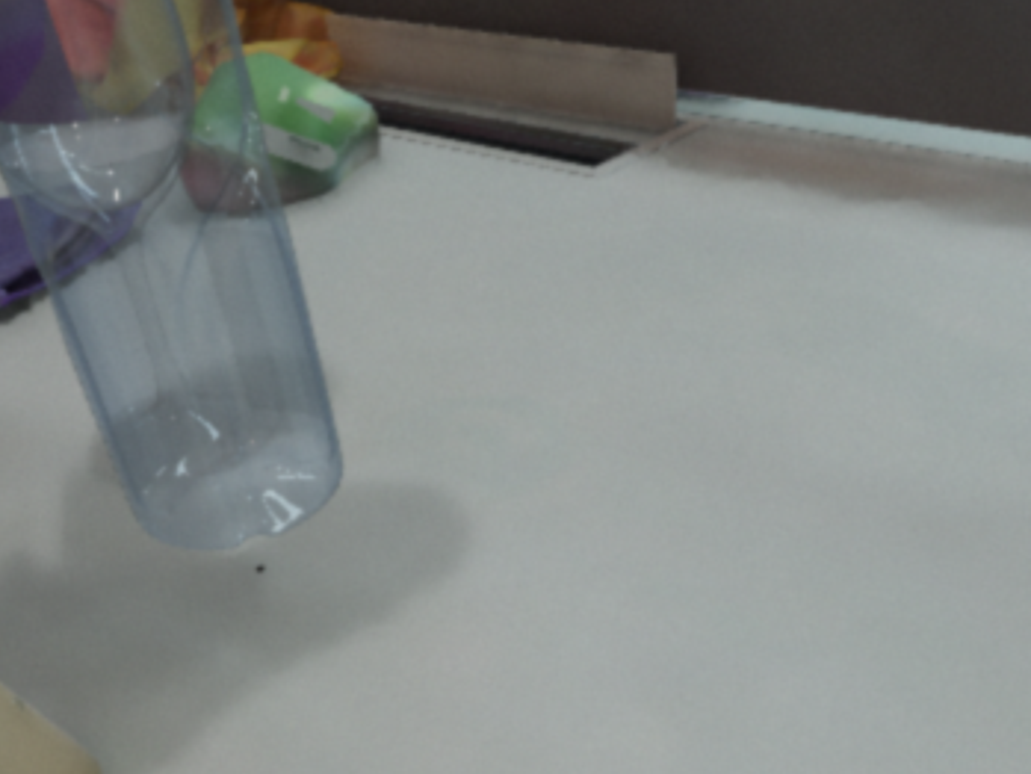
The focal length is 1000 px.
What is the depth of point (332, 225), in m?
0.607
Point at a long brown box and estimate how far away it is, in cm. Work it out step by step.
Location: (610, 75)
Edge pixels: (495, 118), (505, 35)
Size in pixels = sqrt((505 - 495)^2 + (118 - 35)^2) = 84 px
Actual size ≈ 6.4 cm
Depth = focal length * actual size / size in pixels = 1000 * 6.4 / 84 = 76.2 cm
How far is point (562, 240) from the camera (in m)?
0.573
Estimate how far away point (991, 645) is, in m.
0.298
